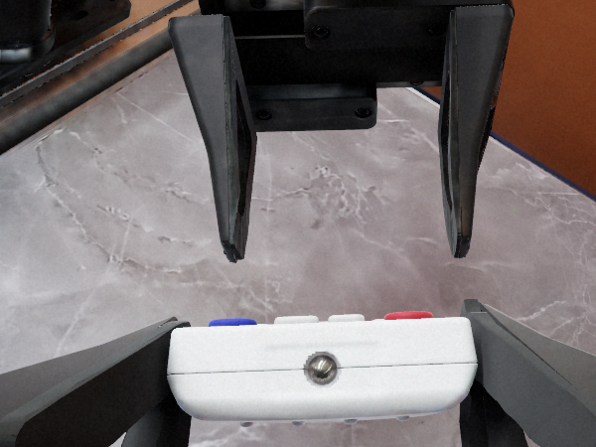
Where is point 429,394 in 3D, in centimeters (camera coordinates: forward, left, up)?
(11.2, -2.0, -2.6)

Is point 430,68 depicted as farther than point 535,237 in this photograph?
No

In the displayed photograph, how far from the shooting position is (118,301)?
1.351 ft

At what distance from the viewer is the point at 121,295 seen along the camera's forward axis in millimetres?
415

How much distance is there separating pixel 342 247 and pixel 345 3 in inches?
10.22

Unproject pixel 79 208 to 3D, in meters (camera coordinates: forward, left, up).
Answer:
(0.447, 0.129, 0.009)

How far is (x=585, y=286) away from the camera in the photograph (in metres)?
0.546

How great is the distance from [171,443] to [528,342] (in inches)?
2.42

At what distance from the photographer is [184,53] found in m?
0.250

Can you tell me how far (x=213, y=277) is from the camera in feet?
1.453

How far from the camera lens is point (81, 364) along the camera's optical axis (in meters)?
0.095

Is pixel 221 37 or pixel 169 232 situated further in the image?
pixel 169 232

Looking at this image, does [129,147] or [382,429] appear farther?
[129,147]

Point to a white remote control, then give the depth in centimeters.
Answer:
(211, 359), 11.5 centimeters

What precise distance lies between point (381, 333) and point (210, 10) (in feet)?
0.616

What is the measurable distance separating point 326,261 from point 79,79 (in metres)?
0.215

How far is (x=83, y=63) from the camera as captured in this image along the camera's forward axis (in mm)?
538

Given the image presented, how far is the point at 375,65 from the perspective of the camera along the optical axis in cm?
28.4
